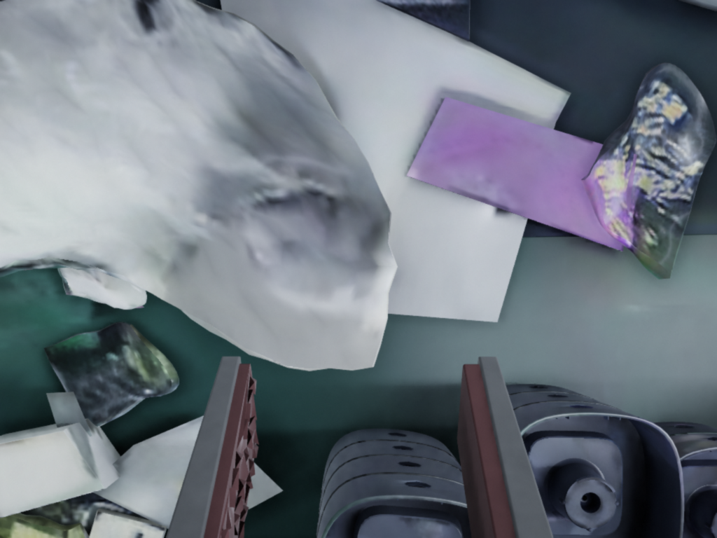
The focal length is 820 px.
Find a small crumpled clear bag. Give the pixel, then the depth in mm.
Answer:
[670, 164], 503 mm

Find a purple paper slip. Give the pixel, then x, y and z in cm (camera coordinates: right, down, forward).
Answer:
(531, 171), at (10.4, -5.9, 49.8)

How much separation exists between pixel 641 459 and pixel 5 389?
0.36 meters

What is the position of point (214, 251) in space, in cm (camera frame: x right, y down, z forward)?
(-7.5, -0.9, 42.9)

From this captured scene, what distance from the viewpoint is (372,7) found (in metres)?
0.51

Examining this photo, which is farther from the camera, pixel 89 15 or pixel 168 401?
pixel 168 401

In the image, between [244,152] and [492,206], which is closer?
[244,152]

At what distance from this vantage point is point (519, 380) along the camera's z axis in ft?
1.64

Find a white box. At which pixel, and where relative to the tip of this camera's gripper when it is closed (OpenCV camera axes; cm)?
(50, 458), offset (-16.5, 7.5, 28.0)

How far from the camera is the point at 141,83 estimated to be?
434 mm

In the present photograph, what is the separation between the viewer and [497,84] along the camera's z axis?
1.656 ft

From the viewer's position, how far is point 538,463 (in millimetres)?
399

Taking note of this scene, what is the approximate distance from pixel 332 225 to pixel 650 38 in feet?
0.79

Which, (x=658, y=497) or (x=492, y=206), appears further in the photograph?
(x=492, y=206)

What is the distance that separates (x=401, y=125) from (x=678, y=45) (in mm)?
181

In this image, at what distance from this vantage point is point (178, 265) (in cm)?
43.1

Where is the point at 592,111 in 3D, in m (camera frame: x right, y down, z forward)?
(0.145, -0.098, 0.512)

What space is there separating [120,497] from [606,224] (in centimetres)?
32.7

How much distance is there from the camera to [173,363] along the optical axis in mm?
495

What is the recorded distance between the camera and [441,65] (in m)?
0.50
